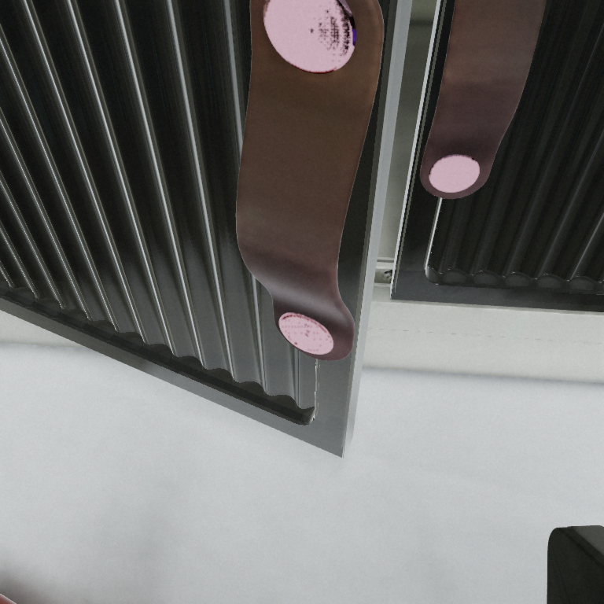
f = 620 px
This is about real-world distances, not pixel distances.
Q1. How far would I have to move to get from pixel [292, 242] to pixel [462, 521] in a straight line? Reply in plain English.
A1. Measured point to point, pixel [292, 242] and pixel [462, 521] are 16.5 cm apart.

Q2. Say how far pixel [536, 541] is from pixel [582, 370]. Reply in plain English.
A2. The segment joining pixel [536, 541] and pixel [582, 370] has a length of 7.5 cm.

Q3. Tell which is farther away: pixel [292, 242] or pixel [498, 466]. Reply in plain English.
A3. Of the two, pixel [292, 242] and pixel [498, 466], the farther is pixel [498, 466].

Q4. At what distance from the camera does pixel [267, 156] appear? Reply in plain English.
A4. The depth of pixel [267, 156] is 10.3 cm.

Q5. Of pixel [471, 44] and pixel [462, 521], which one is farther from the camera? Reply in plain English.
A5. Of pixel [462, 521] and pixel [471, 44], the more remote from the camera is pixel [462, 521].

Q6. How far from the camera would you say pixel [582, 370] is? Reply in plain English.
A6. Looking through the camera, pixel [582, 370] is about 26.0 cm away.

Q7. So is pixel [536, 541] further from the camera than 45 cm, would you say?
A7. no

